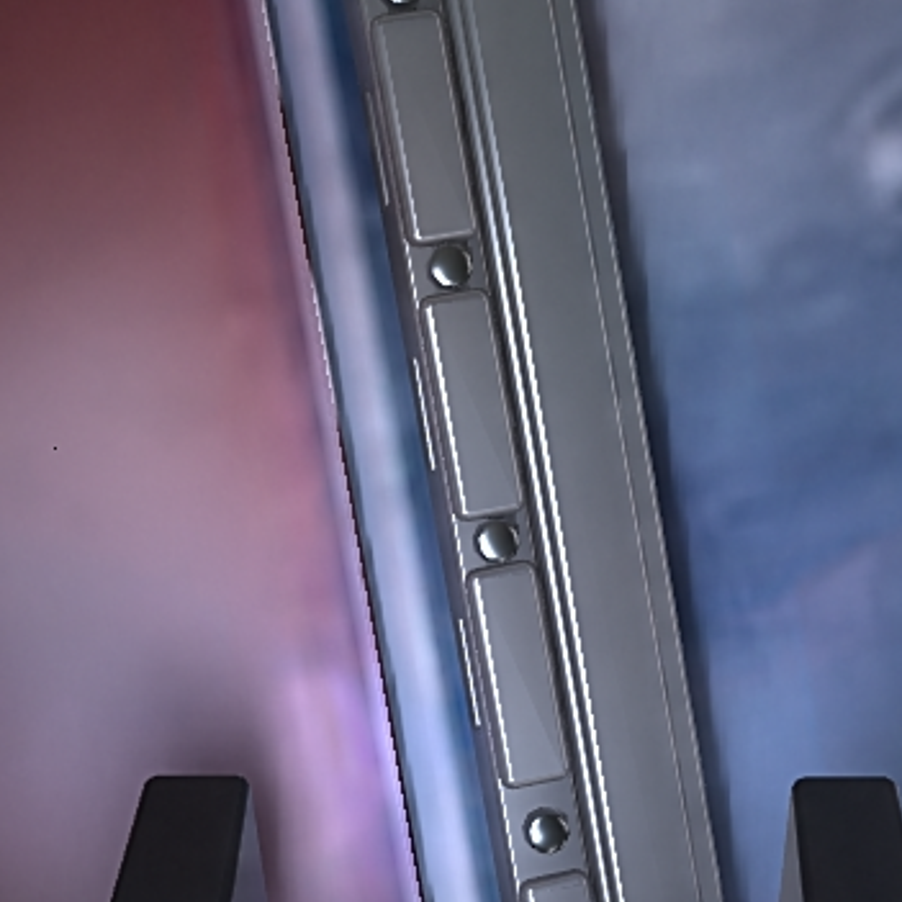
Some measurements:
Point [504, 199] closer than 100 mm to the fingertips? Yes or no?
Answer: Yes.
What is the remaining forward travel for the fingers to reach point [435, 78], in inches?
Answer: 2.0
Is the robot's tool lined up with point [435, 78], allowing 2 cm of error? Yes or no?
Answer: No.
